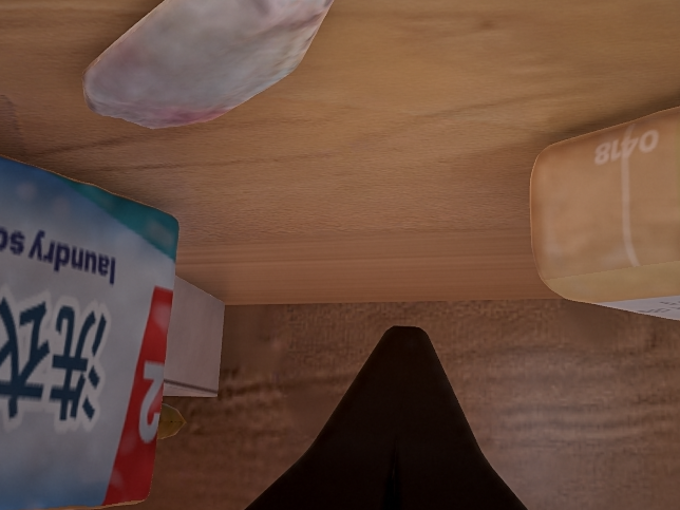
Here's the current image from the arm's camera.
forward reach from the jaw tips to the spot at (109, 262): 2.6 inches
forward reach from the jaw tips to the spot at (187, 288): 6.2 inches
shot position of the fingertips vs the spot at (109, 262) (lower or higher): lower
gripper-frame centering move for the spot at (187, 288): left 3.0 inches, then down 4.5 inches
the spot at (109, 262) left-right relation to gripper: left
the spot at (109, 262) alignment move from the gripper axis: left 2.5 inches, then down 1.4 inches
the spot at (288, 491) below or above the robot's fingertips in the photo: below
